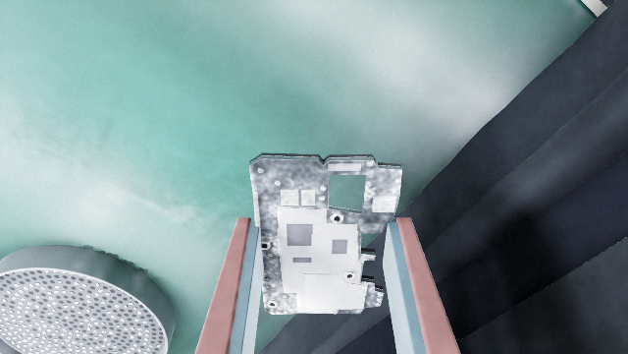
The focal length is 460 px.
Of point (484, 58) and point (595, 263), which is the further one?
point (484, 58)

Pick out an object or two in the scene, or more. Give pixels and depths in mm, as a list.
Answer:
- flat silver-grey plate (304, 247): 146 mm

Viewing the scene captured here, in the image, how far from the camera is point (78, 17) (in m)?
0.187

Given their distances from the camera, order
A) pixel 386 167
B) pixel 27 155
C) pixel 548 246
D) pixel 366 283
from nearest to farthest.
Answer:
pixel 386 167 → pixel 366 283 → pixel 548 246 → pixel 27 155

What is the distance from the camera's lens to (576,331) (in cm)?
14.9

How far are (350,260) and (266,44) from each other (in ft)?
0.327

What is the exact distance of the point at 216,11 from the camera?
0.186 m

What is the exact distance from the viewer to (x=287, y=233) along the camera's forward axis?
0.142m

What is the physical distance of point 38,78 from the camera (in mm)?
203

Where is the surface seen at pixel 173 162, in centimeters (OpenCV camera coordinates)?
(-7.1, -0.7, 22.9)

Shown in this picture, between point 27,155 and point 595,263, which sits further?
point 27,155

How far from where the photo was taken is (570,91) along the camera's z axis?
0.584 ft

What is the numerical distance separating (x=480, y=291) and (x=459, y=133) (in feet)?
0.241

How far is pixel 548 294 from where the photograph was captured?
164mm

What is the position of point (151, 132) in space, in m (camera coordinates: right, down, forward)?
(-0.078, -0.021, 0.219)

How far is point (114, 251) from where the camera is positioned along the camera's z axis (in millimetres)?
265

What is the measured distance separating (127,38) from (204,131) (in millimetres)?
52

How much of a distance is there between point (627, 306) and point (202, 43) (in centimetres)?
18.1
